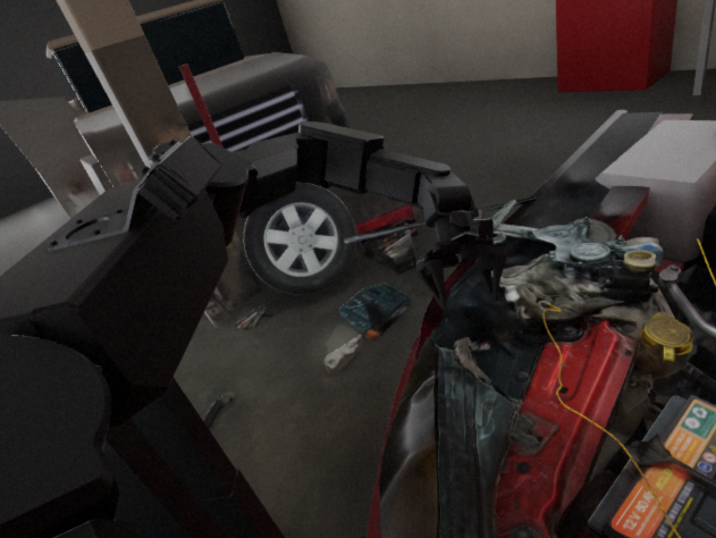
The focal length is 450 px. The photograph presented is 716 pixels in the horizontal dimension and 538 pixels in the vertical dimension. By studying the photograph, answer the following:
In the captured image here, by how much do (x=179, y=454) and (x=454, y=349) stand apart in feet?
1.409

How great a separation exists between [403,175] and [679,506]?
596 mm

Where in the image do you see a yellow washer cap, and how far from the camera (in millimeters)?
(680, 330), 615 millimeters

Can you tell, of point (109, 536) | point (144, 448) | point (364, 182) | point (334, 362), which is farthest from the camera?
point (334, 362)

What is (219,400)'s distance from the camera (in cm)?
224.3

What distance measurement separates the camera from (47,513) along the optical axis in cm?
21.9

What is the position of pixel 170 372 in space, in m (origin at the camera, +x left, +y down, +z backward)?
(0.159, 0.088, -0.381)

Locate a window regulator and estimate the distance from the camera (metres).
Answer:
(592, 238), 0.848 metres

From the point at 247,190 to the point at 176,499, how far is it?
412 mm

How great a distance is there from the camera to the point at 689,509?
1.596 ft

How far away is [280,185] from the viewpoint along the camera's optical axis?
71.8cm

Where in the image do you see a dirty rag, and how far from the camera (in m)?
(466, 350), 0.693 m

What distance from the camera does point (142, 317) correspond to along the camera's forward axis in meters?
0.360

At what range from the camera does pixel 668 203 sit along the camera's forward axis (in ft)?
3.180

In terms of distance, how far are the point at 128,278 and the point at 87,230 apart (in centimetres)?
9.7

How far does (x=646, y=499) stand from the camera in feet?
1.650

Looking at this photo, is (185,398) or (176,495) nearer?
(176,495)

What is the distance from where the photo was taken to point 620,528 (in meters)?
0.488

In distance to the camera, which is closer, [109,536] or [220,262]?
[109,536]

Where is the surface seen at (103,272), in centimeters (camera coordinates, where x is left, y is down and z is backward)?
(18.6, 0.3, -32.8)
